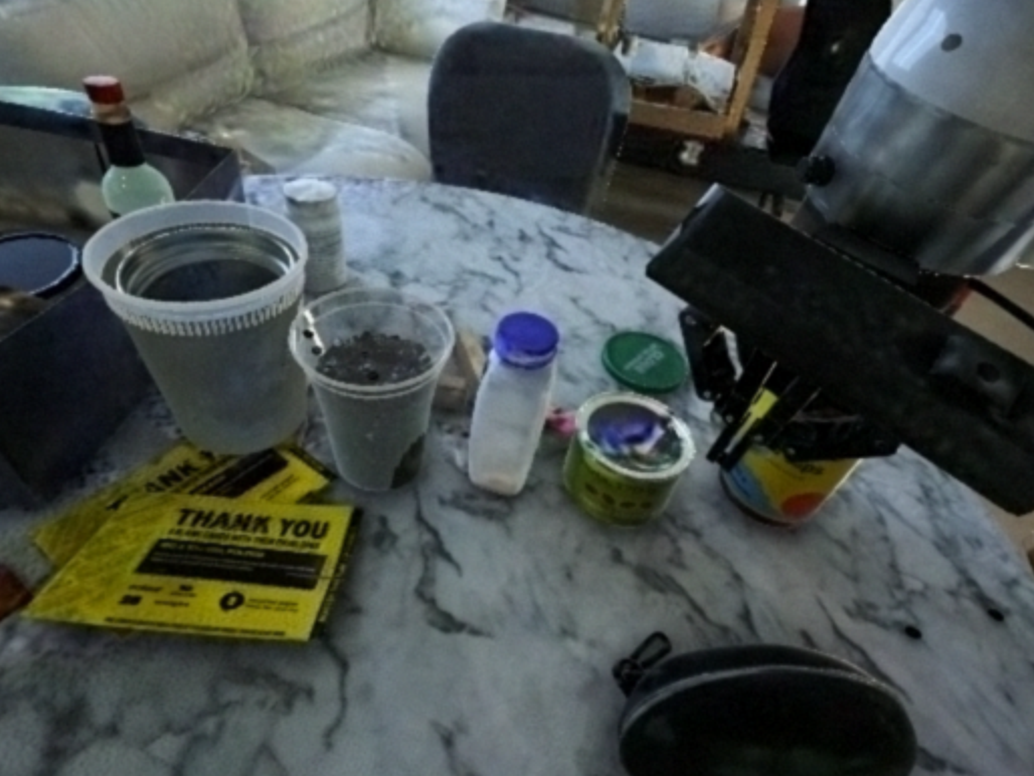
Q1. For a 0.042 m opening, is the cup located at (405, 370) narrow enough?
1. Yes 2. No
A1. 2

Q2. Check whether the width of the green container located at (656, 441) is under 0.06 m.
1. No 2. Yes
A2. 1

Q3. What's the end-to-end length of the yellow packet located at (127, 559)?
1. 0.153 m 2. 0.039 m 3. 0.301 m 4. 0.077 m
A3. 1

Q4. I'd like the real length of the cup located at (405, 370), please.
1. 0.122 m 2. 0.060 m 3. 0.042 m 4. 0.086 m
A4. 1

